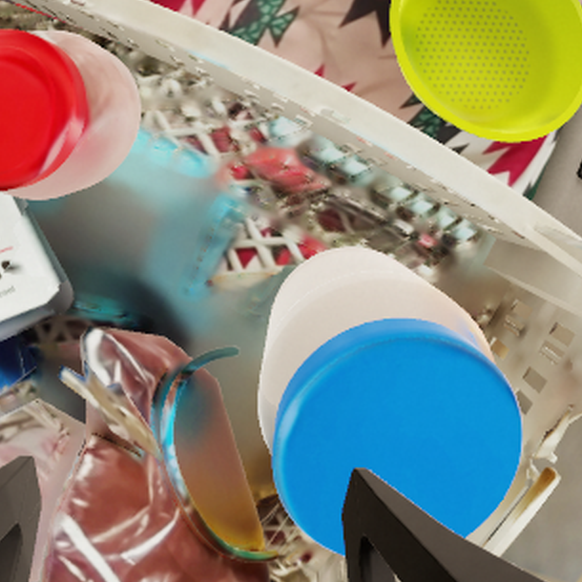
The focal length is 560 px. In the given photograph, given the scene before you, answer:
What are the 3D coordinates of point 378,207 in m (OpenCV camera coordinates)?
(0.051, -0.048, 0.315)

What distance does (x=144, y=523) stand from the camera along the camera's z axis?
0.20m

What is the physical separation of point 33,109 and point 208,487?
181 millimetres

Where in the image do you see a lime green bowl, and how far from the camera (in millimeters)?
(478, 2), 294 millimeters

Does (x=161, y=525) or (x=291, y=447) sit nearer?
(x=291, y=447)

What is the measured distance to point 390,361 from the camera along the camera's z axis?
0.15 metres

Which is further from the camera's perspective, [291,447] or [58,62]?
[58,62]

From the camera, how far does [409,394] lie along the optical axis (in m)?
0.15

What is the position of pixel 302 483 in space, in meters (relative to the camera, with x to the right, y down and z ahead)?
(0.004, 0.057, 0.159)

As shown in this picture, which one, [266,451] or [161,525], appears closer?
[161,525]

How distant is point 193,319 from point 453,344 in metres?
0.20

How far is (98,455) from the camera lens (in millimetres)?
206

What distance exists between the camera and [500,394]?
15.4 cm

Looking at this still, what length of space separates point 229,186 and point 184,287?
0.07 metres

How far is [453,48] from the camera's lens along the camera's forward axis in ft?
0.98

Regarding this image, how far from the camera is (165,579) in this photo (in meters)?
0.20

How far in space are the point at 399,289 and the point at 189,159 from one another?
0.17 meters

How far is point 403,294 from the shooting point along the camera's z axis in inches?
7.24
